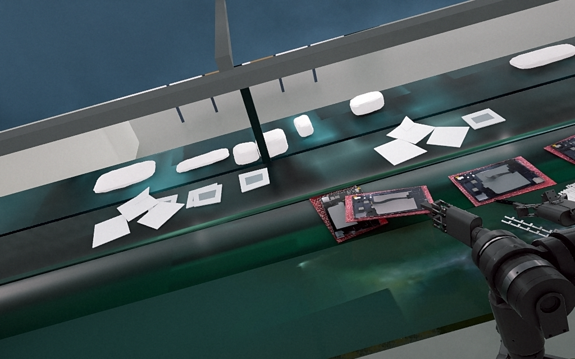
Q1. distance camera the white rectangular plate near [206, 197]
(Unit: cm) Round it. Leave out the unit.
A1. 177

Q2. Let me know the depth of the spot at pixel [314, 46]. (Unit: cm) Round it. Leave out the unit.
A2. 80

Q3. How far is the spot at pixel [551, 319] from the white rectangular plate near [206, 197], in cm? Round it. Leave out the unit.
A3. 141

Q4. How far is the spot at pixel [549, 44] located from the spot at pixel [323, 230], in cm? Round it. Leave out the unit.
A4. 184

